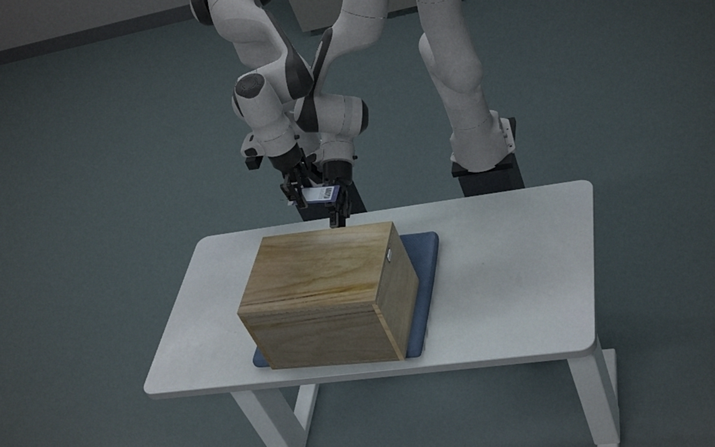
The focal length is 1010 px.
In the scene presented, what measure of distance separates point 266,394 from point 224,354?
0.441 metres

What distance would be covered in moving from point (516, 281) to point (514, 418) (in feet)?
2.509

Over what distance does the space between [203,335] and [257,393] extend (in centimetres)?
35.1

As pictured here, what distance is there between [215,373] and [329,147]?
646mm

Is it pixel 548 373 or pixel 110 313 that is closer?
pixel 548 373

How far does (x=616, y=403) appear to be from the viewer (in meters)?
2.886

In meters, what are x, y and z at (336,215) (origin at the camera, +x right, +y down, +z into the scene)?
(-0.052, -0.020, 2.490)

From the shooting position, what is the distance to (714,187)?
3.486 m

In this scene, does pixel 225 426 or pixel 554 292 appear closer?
pixel 554 292

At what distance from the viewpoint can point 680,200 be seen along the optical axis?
3498 millimetres

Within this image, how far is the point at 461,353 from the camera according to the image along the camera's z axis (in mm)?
2352

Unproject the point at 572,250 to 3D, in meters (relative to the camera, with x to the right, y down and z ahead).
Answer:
(0.526, 0.066, 2.471)

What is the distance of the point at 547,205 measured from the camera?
261.7 centimetres

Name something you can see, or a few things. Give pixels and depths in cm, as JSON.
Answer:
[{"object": "blue cushion", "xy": [420, 249], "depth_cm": 259.9}, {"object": "product tag", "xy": [330, 193], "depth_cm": 239.7}, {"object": "wood drawer cabinet", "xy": [314, 303], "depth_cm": 227.5}]

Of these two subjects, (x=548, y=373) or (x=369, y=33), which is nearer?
(x=369, y=33)

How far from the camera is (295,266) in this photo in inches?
94.09

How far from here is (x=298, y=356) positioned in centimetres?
241.5

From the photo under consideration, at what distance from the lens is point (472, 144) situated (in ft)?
9.009
